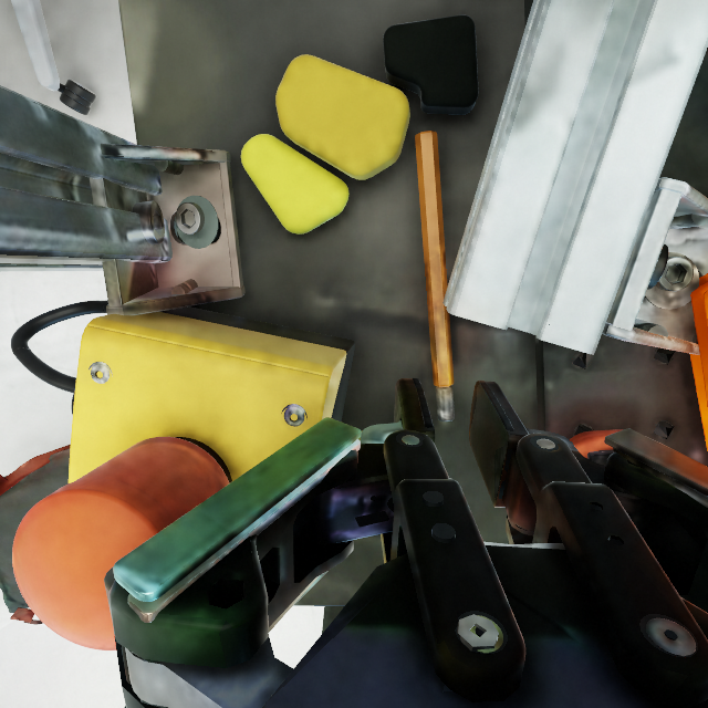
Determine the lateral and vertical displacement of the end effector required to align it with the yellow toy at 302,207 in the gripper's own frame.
left: 4.7cm, then up: 6.0cm

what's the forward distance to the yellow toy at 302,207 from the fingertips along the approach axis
3.2cm

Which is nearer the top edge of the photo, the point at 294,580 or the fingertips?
the fingertips

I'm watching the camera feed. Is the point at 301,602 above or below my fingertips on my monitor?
below

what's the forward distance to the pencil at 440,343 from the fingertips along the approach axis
2.2cm

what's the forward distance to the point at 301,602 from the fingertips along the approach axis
1.4cm

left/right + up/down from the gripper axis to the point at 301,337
left: 4.7cm, then up: 1.9cm

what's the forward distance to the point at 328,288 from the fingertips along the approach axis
3.6cm

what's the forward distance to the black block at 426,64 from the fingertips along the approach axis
3.1cm

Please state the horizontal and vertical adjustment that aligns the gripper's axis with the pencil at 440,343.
right: 0.1cm, then up: 1.4cm

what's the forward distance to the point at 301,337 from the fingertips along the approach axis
1.5cm

